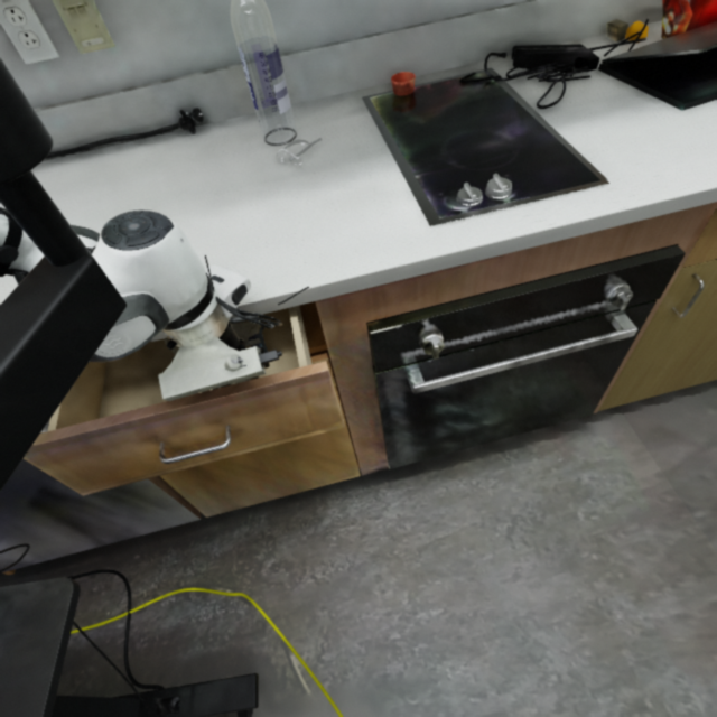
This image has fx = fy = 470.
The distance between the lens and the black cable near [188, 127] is 41.3 inches.
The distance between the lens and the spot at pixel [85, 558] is 54.6 inches.
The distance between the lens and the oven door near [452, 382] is 36.7 inches.
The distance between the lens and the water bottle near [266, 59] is 33.8 inches.
